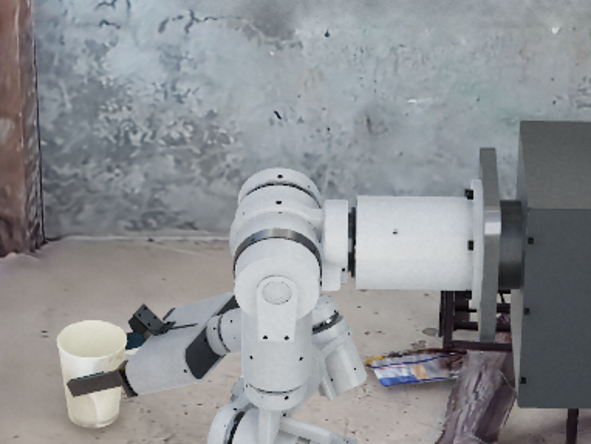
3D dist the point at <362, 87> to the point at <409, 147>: 0.4 ft.
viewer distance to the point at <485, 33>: 14.0 ft.
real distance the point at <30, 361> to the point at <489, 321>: 3.3 ft.
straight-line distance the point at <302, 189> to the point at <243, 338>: 0.7 ft.
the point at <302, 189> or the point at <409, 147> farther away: The point at <409, 147>.
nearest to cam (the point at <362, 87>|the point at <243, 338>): The point at <243, 338>.
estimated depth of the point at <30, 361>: 13.7 ft.
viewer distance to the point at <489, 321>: 10.9 ft.
